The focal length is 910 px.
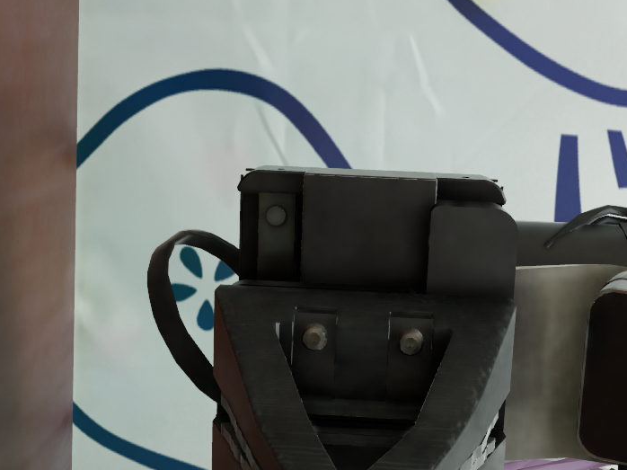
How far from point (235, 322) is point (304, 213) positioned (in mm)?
33

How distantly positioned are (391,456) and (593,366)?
7.0cm

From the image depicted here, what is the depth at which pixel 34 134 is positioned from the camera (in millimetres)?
499

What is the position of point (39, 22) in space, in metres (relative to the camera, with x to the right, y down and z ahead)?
(-0.147, -0.113, 0.494)

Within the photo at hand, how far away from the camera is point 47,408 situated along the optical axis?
55.2 cm

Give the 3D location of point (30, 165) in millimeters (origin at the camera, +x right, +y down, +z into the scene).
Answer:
(-152, -37, 497)

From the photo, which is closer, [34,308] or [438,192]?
[438,192]

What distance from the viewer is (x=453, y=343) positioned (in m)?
0.189

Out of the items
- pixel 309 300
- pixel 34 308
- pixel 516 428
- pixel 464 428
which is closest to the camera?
pixel 464 428

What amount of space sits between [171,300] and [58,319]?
33.4 cm

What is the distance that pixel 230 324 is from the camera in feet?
0.639

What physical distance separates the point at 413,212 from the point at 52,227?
372 millimetres

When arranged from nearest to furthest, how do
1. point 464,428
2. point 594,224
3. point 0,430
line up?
point 464,428 → point 594,224 → point 0,430

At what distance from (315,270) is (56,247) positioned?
1.204ft

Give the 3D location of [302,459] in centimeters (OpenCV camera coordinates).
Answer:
(-0.2, 3.9, 15.7)

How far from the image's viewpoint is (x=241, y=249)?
0.229m

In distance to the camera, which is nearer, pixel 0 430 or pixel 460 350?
pixel 460 350

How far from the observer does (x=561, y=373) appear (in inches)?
9.24

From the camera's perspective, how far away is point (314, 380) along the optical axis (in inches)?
7.79

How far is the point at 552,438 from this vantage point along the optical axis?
0.780 feet

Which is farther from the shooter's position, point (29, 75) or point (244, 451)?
point (29, 75)

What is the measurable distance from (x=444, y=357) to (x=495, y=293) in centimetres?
2.9

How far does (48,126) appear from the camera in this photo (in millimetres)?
521
